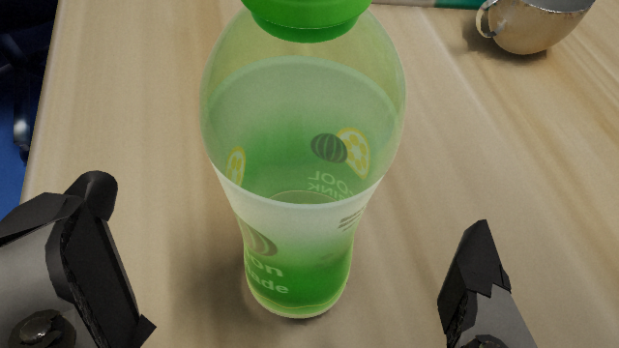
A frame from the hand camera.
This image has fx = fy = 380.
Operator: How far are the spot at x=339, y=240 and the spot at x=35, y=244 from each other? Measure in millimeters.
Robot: They're about 97 mm apart.
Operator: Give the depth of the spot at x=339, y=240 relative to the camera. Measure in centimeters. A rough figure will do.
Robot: Maybe 15 cm.
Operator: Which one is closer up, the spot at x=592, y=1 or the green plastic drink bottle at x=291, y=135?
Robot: The nearer one is the green plastic drink bottle at x=291, y=135.
